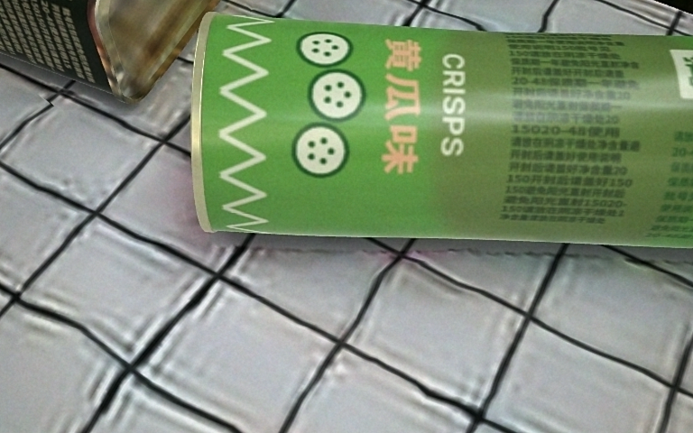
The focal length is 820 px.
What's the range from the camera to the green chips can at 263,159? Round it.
approx. 0.22 m
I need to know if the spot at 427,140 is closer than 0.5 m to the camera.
yes
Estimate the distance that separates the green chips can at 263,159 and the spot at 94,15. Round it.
approx. 0.08 m
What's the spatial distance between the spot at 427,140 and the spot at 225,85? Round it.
approx. 0.06 m
